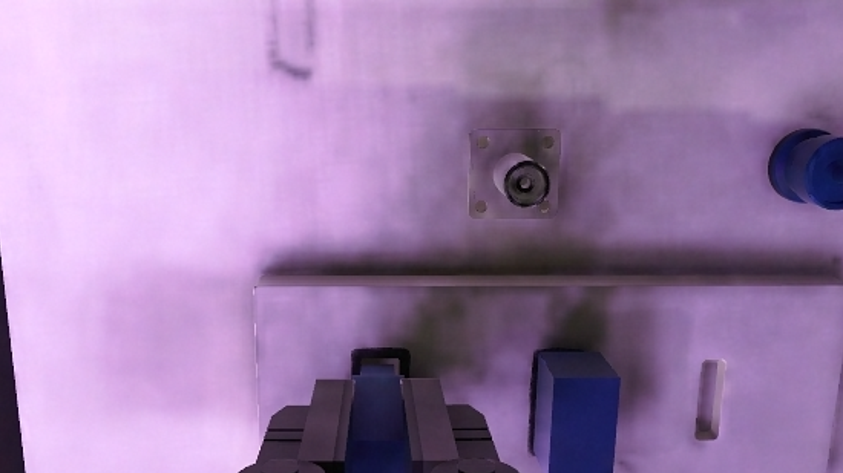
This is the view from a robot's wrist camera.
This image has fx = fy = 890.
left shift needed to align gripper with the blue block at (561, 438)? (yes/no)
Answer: no
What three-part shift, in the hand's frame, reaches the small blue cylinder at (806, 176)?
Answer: 77 mm to the right, then 45 mm up, then 17 mm forward
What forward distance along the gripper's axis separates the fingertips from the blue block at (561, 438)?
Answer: 7 mm
